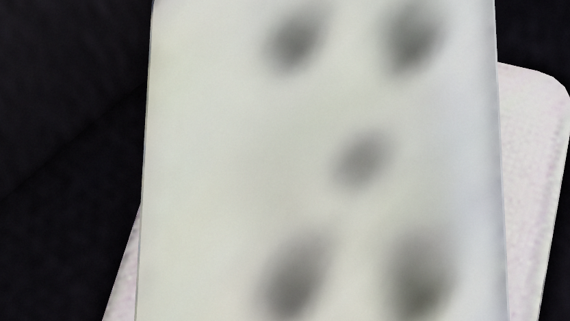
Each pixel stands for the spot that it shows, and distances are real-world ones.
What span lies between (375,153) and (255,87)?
0.019m

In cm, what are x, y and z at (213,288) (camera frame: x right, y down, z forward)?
(-0.9, 1.7, 13.1)

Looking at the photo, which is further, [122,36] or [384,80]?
[122,36]

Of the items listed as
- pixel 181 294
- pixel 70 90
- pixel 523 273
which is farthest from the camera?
pixel 70 90

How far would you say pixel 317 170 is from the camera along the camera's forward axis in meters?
0.137

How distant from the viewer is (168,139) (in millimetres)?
139

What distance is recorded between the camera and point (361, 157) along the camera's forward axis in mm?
138

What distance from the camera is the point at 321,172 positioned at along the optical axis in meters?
0.137

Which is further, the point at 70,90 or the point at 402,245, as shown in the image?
the point at 70,90

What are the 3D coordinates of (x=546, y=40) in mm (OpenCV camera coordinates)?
(53, -24, 204)

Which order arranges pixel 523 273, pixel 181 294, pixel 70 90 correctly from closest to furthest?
pixel 181 294 < pixel 523 273 < pixel 70 90

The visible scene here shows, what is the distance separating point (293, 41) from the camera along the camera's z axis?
14.4 cm

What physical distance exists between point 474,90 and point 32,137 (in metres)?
0.096

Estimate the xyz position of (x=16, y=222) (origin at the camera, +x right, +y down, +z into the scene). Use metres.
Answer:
(-0.053, 0.012, 0.198)

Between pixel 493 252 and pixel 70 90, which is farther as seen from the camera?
pixel 70 90

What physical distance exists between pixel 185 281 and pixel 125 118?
81 mm

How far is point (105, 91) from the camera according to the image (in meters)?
0.205

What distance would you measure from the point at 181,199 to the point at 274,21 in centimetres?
3.0

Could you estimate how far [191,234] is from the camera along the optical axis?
0.134 meters

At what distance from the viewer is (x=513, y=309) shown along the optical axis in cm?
17.7

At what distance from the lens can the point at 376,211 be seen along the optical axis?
13.5 centimetres

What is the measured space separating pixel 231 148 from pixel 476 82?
0.035 meters

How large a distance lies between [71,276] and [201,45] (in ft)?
0.224
